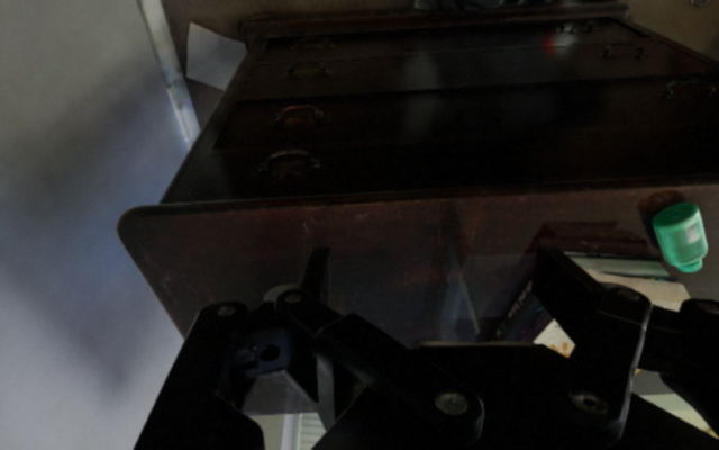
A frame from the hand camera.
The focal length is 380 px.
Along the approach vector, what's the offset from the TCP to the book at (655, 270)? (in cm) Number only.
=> 23.0
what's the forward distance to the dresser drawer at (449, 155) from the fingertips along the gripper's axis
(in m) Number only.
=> 0.301
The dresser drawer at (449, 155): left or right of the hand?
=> right
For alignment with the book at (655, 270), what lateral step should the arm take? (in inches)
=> right: 12.0
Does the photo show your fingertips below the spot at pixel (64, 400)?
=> no
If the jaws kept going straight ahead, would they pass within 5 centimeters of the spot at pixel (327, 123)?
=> no
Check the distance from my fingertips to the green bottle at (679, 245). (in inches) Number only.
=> 15.0
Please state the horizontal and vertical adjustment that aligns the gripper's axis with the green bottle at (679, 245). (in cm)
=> right: 30.4 and down: 8.8
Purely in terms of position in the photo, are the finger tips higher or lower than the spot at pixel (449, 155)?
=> lower
